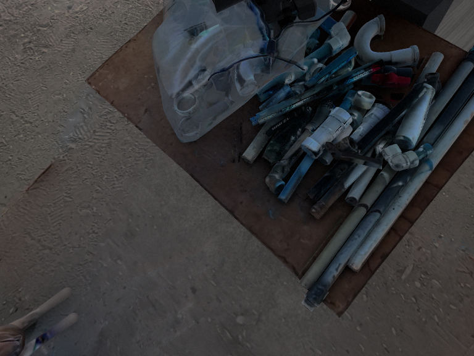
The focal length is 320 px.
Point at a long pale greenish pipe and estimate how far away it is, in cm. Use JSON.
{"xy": [381, 178], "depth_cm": 58.4}
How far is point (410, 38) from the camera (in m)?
0.681
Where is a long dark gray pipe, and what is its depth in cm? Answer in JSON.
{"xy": [320, 292], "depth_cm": 53.9}
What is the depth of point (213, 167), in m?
0.665
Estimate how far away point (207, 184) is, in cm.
65.7
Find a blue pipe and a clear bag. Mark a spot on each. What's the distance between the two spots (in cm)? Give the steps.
Blue pipe: at (321, 89), depth ~ 61.9 cm
Clear bag: at (211, 59), depth ~ 55.4 cm
Offset in the image plane ~ 21.4 cm
Depth offset = 61.9 - 55.4 = 6.5 cm
Total distance = sqrt(offset in the image plane**2 + depth offset**2) = sqrt(21.4**2 + 6.5**2) = 22.4 cm
